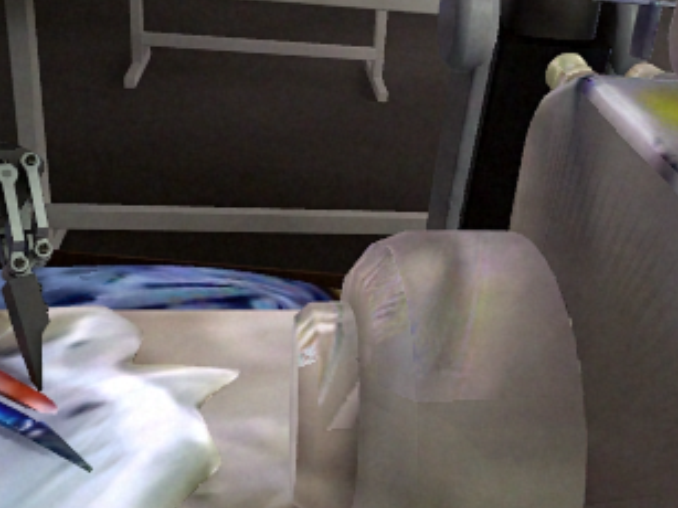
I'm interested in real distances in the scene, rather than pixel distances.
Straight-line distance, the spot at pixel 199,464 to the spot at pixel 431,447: 158 mm.
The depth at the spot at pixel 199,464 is 376 mm.
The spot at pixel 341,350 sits 283 mm from the camera.
